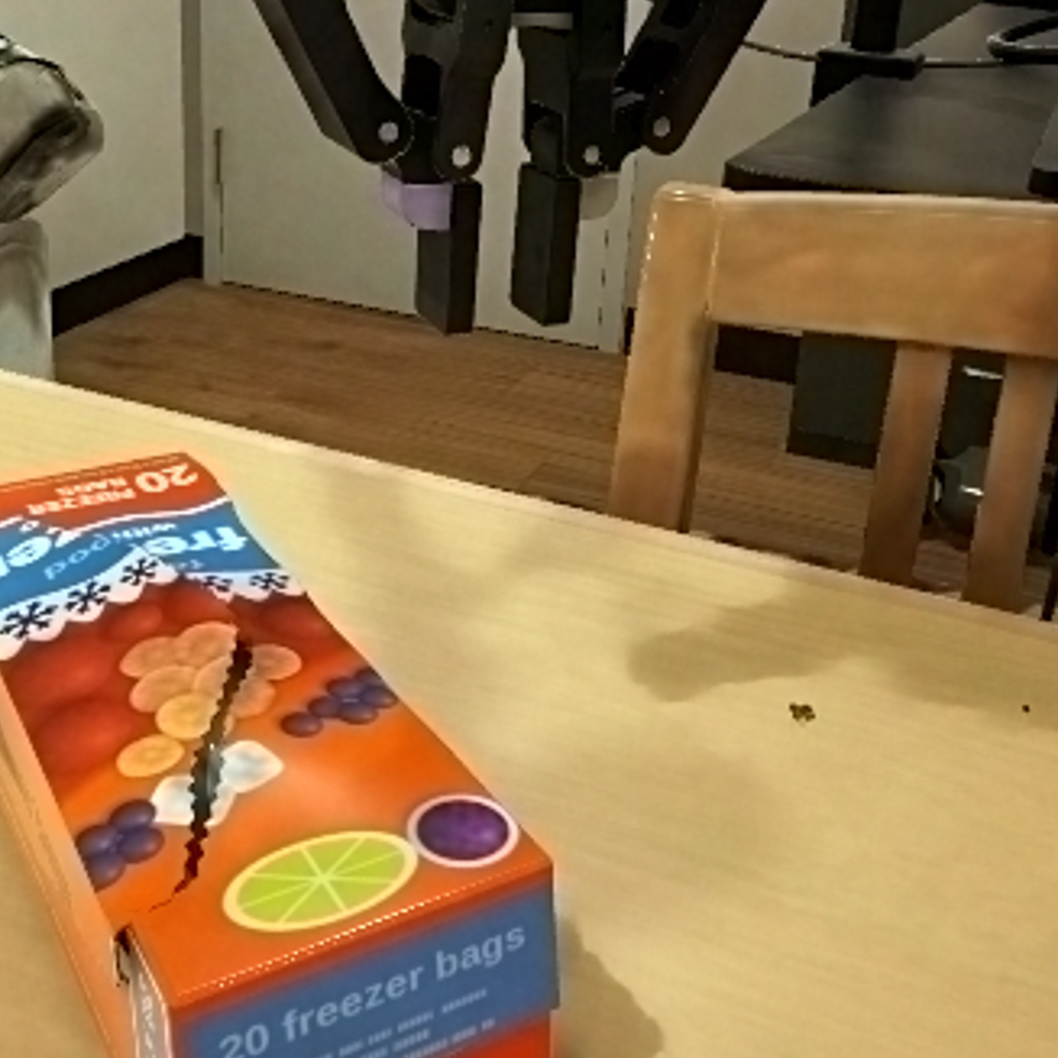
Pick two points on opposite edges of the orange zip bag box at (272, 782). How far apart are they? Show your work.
Actual size ≈ 9.5 cm
Opposite edges: (36, 883), (420, 720)
Size in pixels = √((420 - 36)² + (883 - 720)²) = 417 px
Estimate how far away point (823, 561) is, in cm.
217.7
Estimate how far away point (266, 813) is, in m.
0.28
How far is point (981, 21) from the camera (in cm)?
144.3
